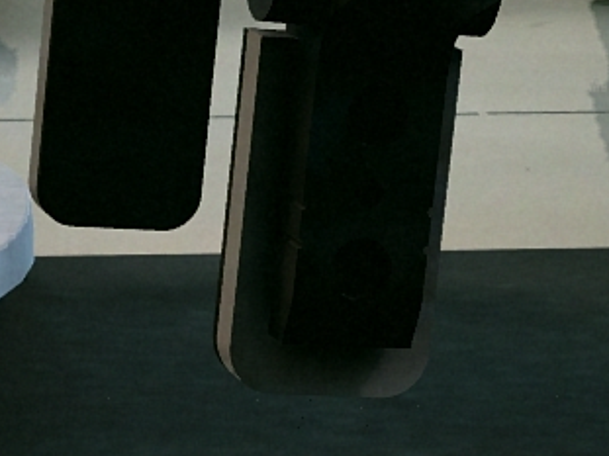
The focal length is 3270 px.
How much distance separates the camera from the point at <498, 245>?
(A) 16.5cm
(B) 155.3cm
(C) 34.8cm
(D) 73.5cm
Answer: D
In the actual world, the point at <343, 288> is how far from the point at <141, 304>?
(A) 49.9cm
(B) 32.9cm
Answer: B
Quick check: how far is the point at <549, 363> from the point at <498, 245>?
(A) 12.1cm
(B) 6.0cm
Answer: A
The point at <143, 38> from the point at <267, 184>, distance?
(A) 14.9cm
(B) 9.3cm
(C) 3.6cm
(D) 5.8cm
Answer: B
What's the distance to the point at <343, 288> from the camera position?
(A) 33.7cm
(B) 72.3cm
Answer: A
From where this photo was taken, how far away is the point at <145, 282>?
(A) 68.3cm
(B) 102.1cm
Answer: A
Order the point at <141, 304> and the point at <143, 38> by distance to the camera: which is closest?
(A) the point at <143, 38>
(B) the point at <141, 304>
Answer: A
